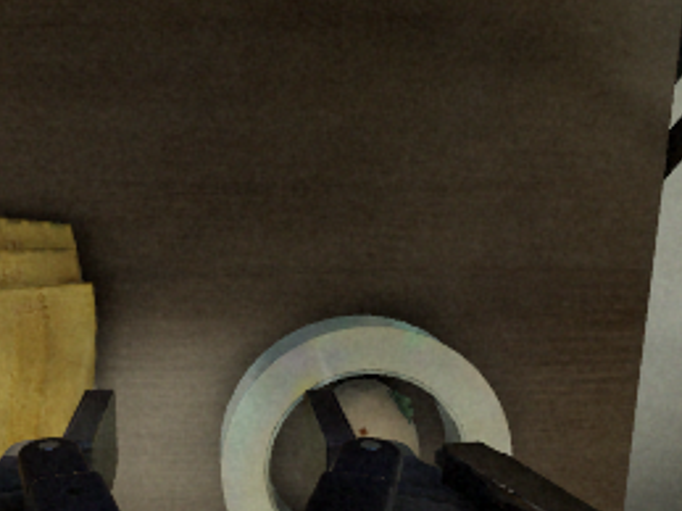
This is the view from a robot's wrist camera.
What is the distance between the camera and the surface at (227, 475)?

That's 0.280 m.

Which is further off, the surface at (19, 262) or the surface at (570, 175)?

The surface at (570, 175) is the farther one.

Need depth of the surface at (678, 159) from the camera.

Close to 0.323 m.

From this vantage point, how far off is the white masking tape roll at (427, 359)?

Close to 0.290 m.

